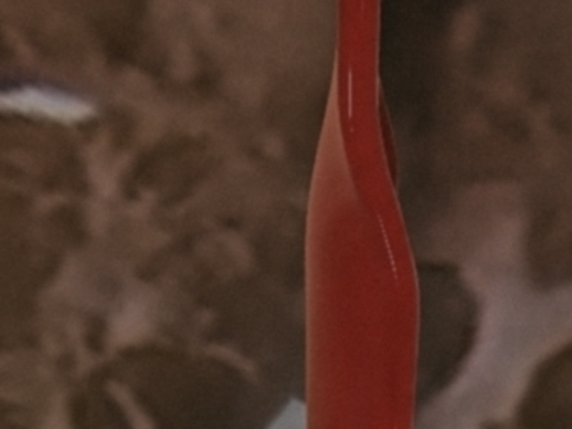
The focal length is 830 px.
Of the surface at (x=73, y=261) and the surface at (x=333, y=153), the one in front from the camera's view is the surface at (x=333, y=153).
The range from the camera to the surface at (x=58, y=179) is 7.5 centimetres.
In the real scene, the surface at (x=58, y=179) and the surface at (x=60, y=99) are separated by 0.7 centimetres, point to point.
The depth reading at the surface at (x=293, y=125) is 7.1 centimetres.
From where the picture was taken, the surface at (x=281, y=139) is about 7.2 centimetres away.
